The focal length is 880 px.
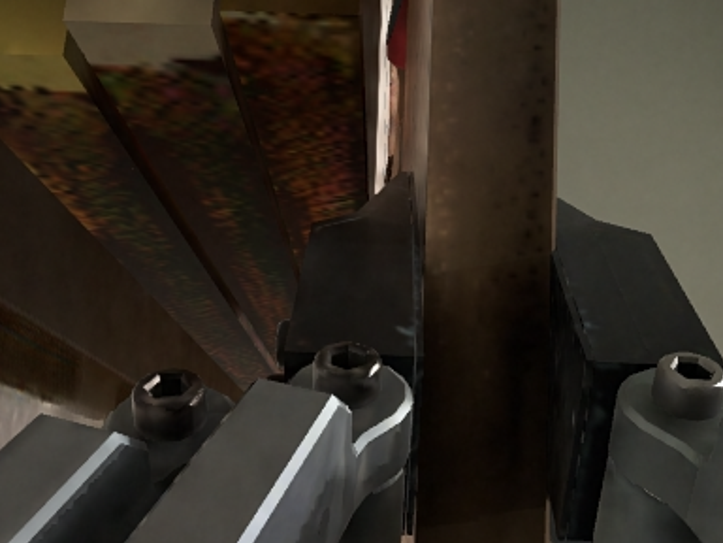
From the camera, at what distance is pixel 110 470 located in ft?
0.170

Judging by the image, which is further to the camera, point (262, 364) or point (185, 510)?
point (262, 364)

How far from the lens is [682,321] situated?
3.19 inches

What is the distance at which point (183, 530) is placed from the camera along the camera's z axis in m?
0.046

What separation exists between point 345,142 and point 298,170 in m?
0.018

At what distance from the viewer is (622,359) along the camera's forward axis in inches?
2.96

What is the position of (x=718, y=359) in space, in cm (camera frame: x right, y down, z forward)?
(3.1, 0.8, 7.6)

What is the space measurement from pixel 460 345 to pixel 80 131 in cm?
8.3

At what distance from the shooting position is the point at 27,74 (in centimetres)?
12.7

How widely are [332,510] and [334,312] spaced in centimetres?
2.5

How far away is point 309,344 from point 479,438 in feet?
0.083

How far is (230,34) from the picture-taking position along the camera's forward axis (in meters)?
0.131

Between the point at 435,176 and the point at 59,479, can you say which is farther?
the point at 435,176

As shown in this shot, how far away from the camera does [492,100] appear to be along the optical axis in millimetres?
94

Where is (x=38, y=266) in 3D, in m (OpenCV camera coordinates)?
(-0.127, -0.002, 0.351)

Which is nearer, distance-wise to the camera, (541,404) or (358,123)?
(541,404)

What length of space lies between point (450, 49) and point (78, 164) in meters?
0.088

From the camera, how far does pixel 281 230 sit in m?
0.206

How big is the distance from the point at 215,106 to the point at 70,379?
11.01 inches

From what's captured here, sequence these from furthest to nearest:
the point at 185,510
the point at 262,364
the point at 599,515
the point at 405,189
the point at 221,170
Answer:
the point at 262,364
the point at 221,170
the point at 405,189
the point at 599,515
the point at 185,510

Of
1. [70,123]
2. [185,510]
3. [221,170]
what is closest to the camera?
[185,510]

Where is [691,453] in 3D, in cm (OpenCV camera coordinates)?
(2.4, 1.3, 6.3)

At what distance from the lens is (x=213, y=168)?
6.65 inches
